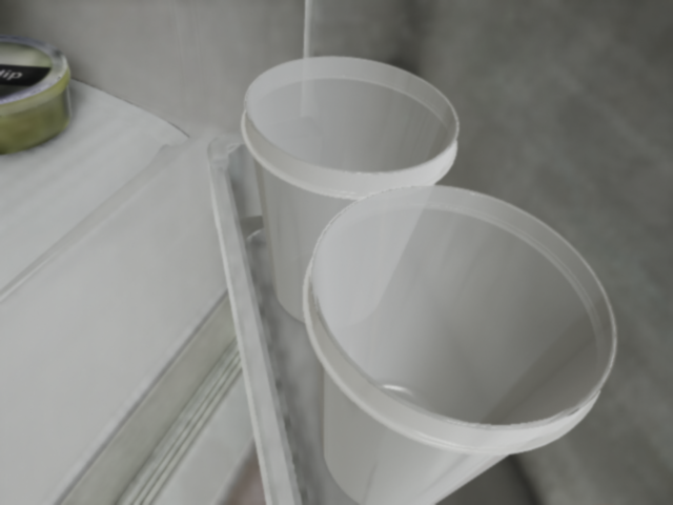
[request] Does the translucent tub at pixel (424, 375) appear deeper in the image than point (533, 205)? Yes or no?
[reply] yes
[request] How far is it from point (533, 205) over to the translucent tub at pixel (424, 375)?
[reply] 0.097 metres
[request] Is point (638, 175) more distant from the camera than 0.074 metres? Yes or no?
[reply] yes
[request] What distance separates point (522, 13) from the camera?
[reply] 0.191 metres
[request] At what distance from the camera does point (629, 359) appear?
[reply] 0.164 metres
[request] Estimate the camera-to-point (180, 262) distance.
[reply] 0.333 metres
